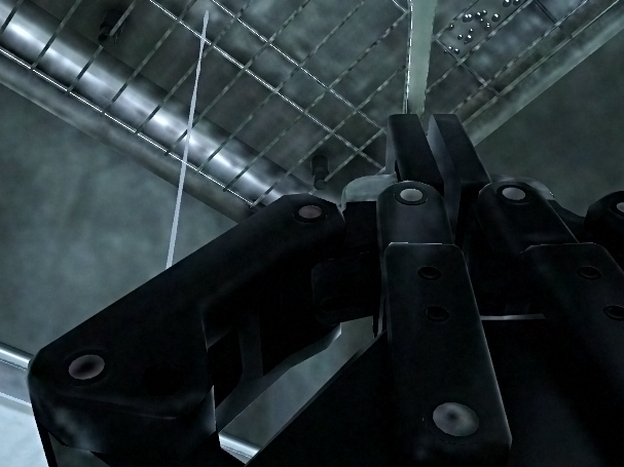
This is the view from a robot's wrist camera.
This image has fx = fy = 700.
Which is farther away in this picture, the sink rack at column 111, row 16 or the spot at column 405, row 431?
sink rack at column 111, row 16
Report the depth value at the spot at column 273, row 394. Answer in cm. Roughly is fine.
48
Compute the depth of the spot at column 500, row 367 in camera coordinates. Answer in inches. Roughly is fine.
4
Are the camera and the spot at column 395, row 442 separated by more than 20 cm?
no
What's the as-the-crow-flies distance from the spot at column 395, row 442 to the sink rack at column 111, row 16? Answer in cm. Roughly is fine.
44
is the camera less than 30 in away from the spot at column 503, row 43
yes
